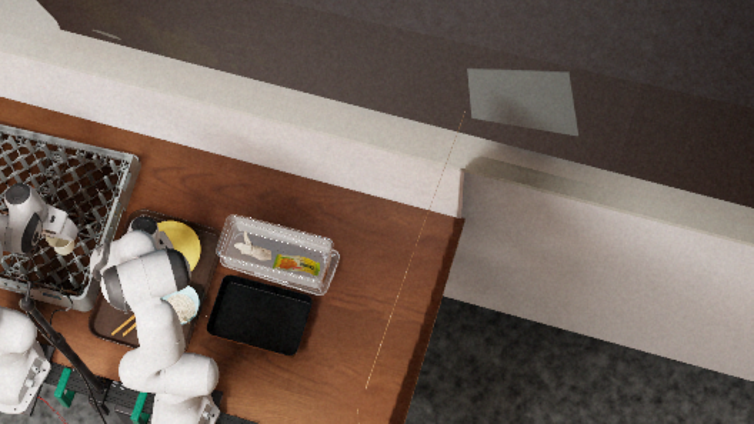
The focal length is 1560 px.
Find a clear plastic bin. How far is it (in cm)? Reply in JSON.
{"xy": [266, 231], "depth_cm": 447.9}
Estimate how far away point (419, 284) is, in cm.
443.2
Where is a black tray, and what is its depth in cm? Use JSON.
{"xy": [270, 321], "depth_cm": 441.9}
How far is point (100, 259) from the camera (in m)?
4.036
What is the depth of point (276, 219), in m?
4.544
